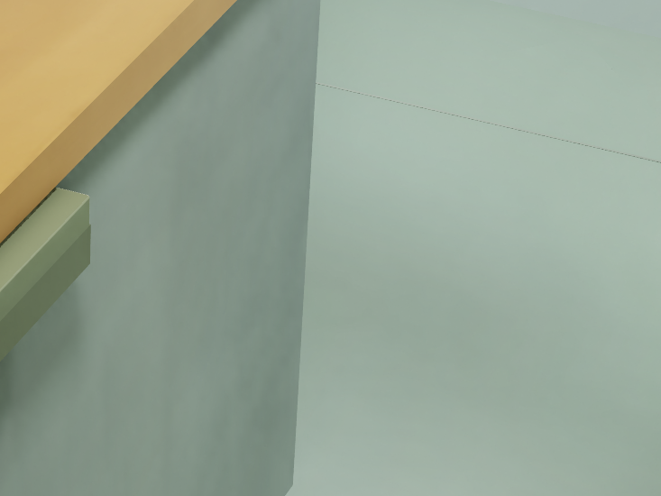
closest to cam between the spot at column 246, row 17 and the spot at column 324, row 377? The spot at column 246, row 17.
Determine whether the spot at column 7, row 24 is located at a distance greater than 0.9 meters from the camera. Yep.
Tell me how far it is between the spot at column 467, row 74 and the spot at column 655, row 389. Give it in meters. 0.40 meters.
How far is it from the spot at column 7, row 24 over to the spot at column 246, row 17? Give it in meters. 0.13 meters.
